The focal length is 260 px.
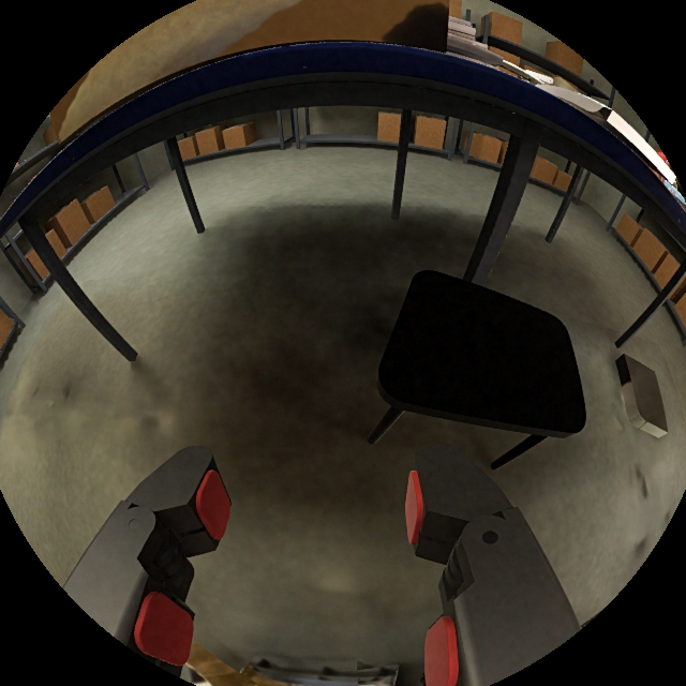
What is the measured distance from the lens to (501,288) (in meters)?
1.00

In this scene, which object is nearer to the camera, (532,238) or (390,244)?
(390,244)

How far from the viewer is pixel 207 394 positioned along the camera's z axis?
725 mm

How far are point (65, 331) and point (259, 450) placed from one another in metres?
1.51

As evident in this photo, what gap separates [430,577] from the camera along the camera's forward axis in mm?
429

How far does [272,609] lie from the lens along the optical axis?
377mm

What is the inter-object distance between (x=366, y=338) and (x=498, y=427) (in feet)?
1.80

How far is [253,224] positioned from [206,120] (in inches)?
46.03

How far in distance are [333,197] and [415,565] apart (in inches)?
72.14

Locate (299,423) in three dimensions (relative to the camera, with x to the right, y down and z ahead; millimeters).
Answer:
(-120, 224, 682)

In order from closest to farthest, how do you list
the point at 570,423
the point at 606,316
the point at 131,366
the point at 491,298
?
the point at 570,423
the point at 491,298
the point at 131,366
the point at 606,316

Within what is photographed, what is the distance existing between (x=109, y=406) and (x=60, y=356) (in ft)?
2.30

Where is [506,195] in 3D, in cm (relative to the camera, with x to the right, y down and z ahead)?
(29.0, -26.1, 33.8)

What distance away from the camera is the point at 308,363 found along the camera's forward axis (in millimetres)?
792

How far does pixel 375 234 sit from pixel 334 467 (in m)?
1.08

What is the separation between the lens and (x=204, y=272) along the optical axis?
3.510ft

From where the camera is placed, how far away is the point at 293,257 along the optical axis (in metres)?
1.10

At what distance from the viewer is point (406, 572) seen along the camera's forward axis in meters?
0.44

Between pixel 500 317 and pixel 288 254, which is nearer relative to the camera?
pixel 500 317

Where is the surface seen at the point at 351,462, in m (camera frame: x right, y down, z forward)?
(0.021, 0.312, 0.621)

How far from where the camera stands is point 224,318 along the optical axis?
2.957 ft

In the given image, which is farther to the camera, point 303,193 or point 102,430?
point 303,193

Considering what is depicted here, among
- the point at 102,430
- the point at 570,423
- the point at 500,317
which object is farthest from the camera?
the point at 102,430
